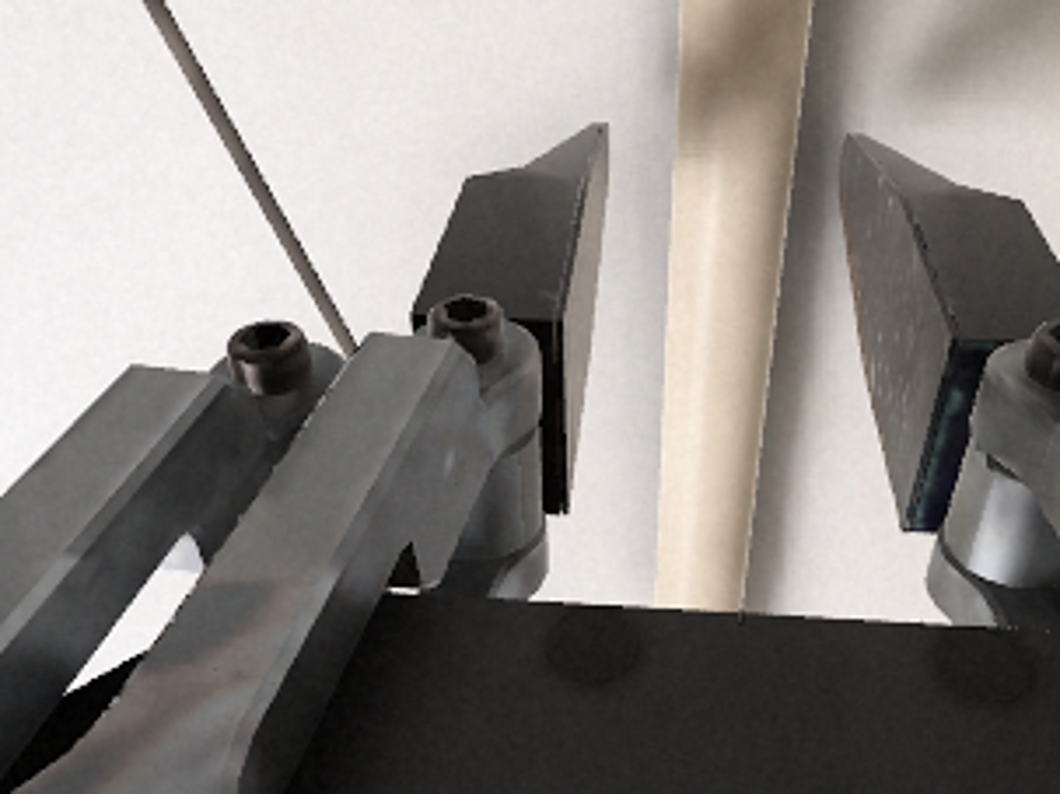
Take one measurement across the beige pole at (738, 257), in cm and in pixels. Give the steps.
Physical size ≈ 1.6 cm
Endpoints: (669, 254), (783, 259)
Size in the image = √((783 - 669)² + (259 - 254)²) = 114 px
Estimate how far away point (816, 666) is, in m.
0.050
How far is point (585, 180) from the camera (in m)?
0.099
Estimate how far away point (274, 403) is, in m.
0.067
